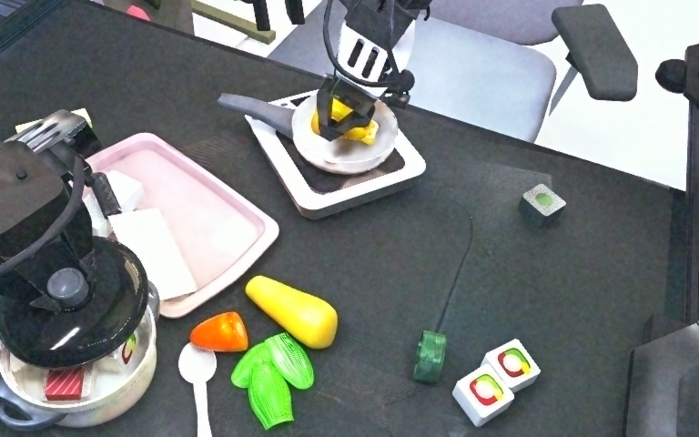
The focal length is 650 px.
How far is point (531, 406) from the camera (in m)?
0.57
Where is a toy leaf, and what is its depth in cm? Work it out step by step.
Pixel: (274, 410)
Edges: (256, 359), (279, 423)
Size in pixels = √((279 − 256)² + (423 − 359)²) = 68 px
Physical size ≈ 5.8 cm
Distance from the camera = focal length × physical size / size in pixels = 650 × 5.8 / 68 = 55.4 cm
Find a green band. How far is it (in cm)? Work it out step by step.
Pixel: (431, 360)
Edges: (424, 381), (435, 333)
Size in pixels = √((435 − 424)² + (381 − 333)²) = 49 px
Physical size ≈ 4.2 cm
Distance from the camera = focal length × physical size / size in pixels = 650 × 4.2 / 49 = 55.7 cm
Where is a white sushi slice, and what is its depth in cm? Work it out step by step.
Pixel: (486, 388)
Edges: (468, 375), (497, 415)
Size in pixels = √((497 − 468)² + (415 − 375)²) = 49 px
Physical size ≈ 4.0 cm
Distance from the camera = focal length × physical size / size in pixels = 650 × 4.0 / 49 = 53.1 cm
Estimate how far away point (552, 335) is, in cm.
61.7
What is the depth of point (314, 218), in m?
0.67
